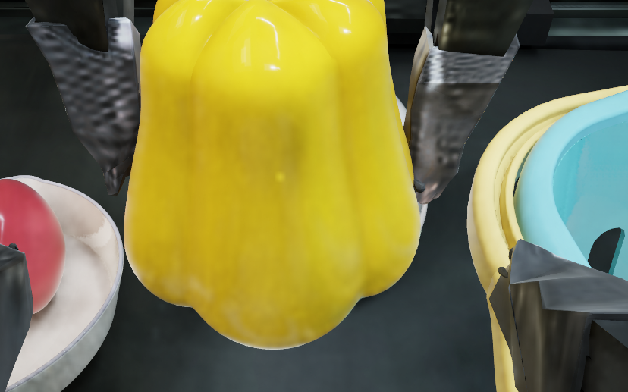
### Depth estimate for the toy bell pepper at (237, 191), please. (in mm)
The toy bell pepper at (237, 191) sits 100 mm from the camera.

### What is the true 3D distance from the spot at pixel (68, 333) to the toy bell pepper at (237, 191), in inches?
Between the spot at pixel (68, 333) and the toy bell pepper at (237, 191), the distance is 8.4 in.

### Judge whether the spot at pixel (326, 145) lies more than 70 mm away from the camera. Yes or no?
Yes

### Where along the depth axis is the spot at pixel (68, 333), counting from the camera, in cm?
Seen from the camera, the spot at pixel (68, 333) lies at a depth of 28.8 cm.

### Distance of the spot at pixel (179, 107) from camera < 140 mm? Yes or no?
Yes

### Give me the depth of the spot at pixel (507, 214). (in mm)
The z-distance from the camera to the spot at pixel (507, 214) is 177 mm.

